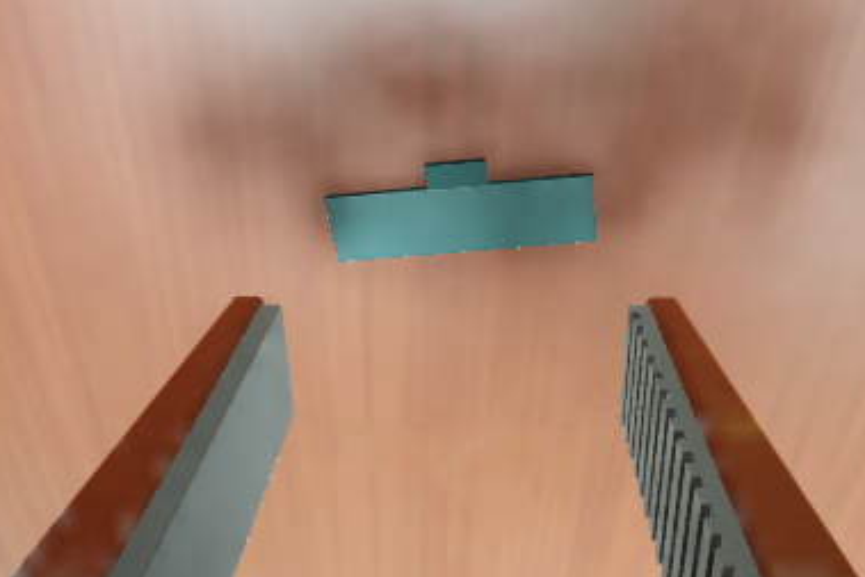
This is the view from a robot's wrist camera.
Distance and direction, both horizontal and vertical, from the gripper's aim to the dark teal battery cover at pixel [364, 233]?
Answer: Just 2.0 cm left and 0.3 cm up.
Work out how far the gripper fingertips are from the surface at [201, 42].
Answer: Close to 7.2 cm.
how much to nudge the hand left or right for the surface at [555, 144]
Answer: Best guess: 1.8 cm right.
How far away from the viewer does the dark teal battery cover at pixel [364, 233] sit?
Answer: It's 16.6 cm away.
